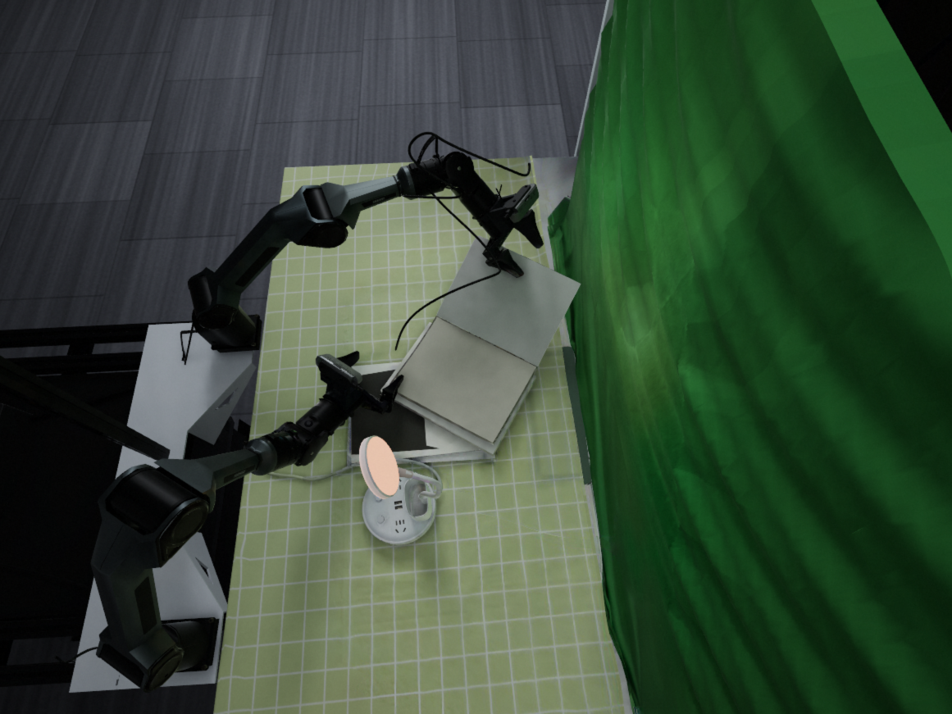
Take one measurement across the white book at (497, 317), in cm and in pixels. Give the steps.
Physical size ≈ 36.5 cm
Endpoints: (440, 417), (530, 260)
Size in pixels = √((530 - 440)² + (417 - 260)²) = 181 px
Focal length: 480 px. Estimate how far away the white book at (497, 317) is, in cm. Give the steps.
Depth = focal length × physical size / size in pixels = 480 × 36.5 / 181 = 96.8 cm
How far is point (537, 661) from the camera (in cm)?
80.5
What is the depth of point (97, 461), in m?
0.98
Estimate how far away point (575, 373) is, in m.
1.00
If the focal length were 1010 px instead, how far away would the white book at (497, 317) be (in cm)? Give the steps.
Depth = focal length × physical size / size in pixels = 1010 × 36.5 / 181 = 203.7 cm
